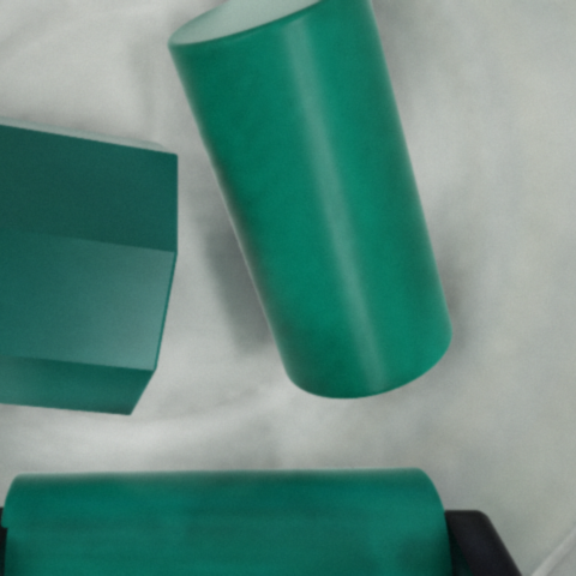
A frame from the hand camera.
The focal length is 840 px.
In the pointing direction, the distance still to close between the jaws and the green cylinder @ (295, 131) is 0.7 cm.
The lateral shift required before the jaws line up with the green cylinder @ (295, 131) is 0.9 cm to the right.
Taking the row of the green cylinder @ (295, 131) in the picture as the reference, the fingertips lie below it.
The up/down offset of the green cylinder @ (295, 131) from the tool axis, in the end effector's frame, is 6.0 cm up.
